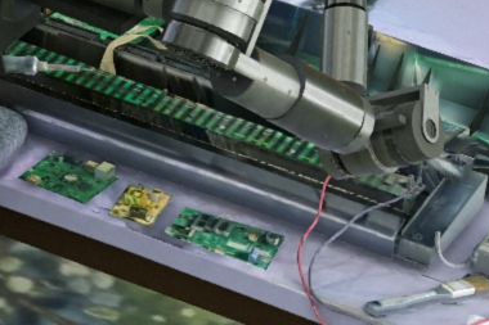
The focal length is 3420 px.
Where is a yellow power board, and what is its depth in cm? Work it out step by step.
Pixel: (142, 199)
Edge pixels: (118, 197), (161, 209)
Apparent size = sqrt((161 - 118)^2 + (209 - 197)^2) = 45 px
Physical size ≈ 5.9 cm
Distance from the camera = focal length * physical size / apparent size = 3420 * 5.9 / 45 = 448.4 cm
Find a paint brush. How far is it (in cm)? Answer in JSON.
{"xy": [466, 287], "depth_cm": 436.2}
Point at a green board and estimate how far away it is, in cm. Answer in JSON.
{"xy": [63, 170], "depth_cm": 450.7}
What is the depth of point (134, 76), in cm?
467.1
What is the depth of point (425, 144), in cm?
415.9
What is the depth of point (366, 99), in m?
4.23
